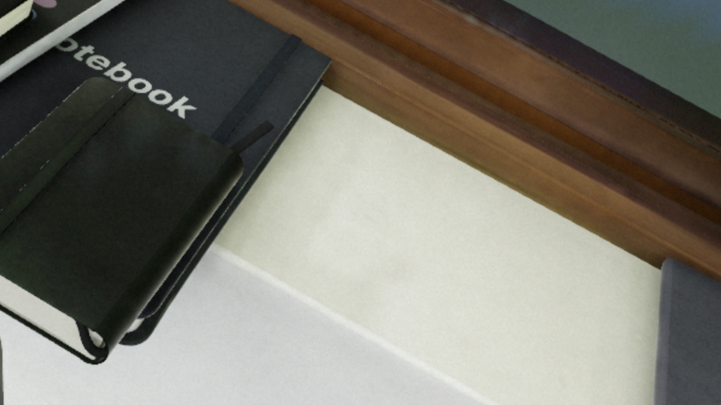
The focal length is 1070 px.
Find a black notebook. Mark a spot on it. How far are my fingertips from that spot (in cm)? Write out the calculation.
Where the fingertips would meet: at (386, 390), depth ≈ 10.3 cm
Black notebook: at (59, 228), depth ≈ 34.9 cm
Forward = object depth - fingertip depth = 34.9 - 10.3 = 24.6 cm
Right of the fingertips ≈ -8.3 cm
Down from the fingertips ≈ 1.1 cm
Total distance = sqrt(forward^2 + right^2 + down^2) = sqrt(24.6^2 + (-8.3)^2 + 1.1^2) = 26.0 cm
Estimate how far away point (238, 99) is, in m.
0.467
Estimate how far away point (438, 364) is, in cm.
41.3
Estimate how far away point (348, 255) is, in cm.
44.2
